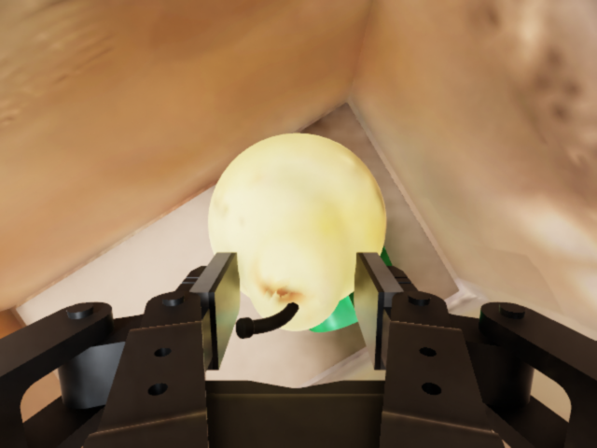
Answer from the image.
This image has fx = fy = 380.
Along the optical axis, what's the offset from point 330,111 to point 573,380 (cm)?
-19.0
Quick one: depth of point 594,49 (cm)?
7.5
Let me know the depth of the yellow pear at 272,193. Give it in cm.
12.7
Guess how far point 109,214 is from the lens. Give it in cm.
20.5
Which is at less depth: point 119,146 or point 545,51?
point 545,51
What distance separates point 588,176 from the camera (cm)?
9.9
